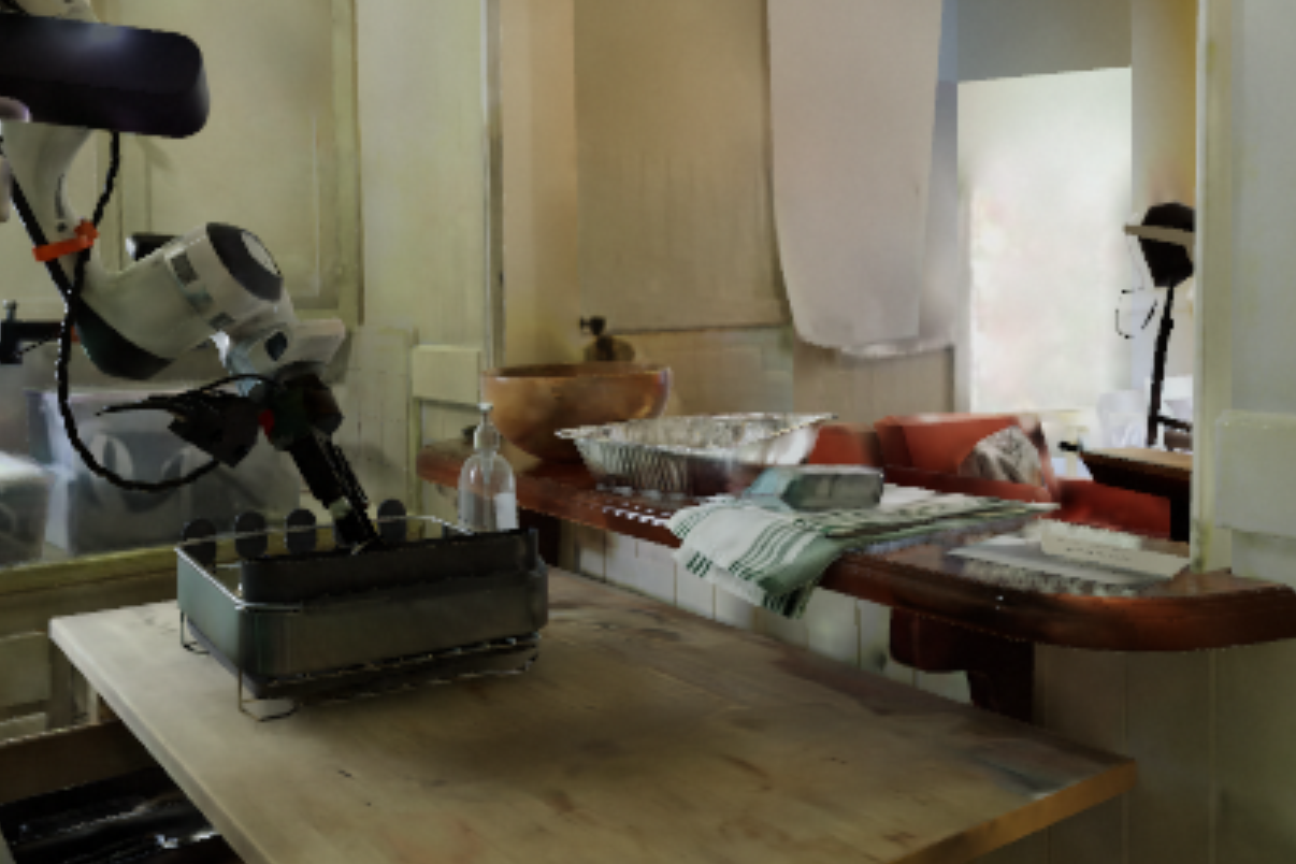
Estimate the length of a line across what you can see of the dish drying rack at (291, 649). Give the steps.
Actual span ≈ 40.1 cm
Edges: (181, 620), (547, 599)
Span in pixels = √((547 - 181)² + (620 - 599)²) = 367 px
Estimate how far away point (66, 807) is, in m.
1.314
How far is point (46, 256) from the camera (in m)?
1.074
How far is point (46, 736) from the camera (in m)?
1.362
